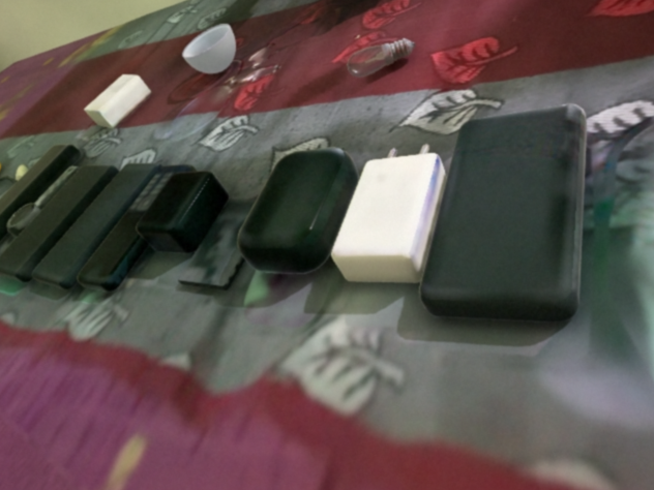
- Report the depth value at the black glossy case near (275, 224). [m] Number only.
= 0.290
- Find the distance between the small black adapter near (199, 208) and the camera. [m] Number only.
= 0.357
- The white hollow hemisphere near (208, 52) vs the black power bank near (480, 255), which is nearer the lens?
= black power bank
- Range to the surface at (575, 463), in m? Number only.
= 0.180
